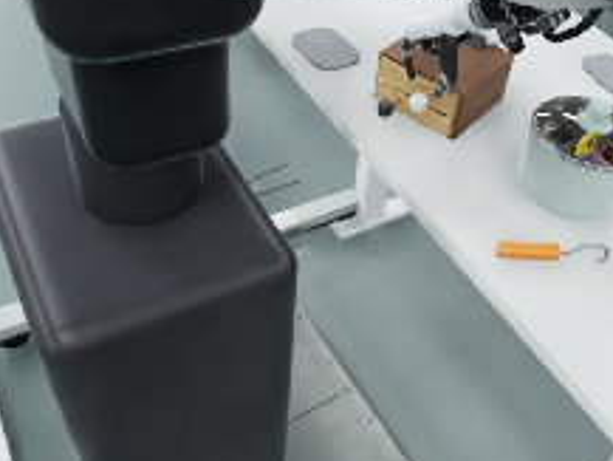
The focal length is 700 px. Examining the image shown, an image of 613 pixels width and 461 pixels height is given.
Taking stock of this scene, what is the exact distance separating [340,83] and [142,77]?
1.545ft

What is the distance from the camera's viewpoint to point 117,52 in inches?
24.06

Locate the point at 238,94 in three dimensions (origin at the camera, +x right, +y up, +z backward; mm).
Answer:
(-222, 478, -2491)

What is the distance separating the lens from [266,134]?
2.35 m

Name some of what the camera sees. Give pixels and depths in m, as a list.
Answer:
- green pot (586, 193): 0.864 m

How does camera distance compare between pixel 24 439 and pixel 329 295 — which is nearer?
pixel 24 439

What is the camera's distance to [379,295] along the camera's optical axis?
1.90 m

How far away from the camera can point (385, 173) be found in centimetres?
97.0

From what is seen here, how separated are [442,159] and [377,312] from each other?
0.93 m

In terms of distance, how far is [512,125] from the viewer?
3.443 feet

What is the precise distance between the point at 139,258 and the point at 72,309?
0.302 feet

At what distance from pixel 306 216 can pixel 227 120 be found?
1.18 metres

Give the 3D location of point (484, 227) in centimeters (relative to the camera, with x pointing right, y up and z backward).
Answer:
(23.5, 0.5, -89.5)

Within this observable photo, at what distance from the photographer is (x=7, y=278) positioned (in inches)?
74.79

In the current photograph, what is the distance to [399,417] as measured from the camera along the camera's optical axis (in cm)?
165.1

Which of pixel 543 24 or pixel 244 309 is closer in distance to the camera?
pixel 543 24

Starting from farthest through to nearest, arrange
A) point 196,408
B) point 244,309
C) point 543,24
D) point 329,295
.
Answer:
point 329,295, point 196,408, point 244,309, point 543,24

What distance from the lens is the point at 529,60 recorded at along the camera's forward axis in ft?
3.88
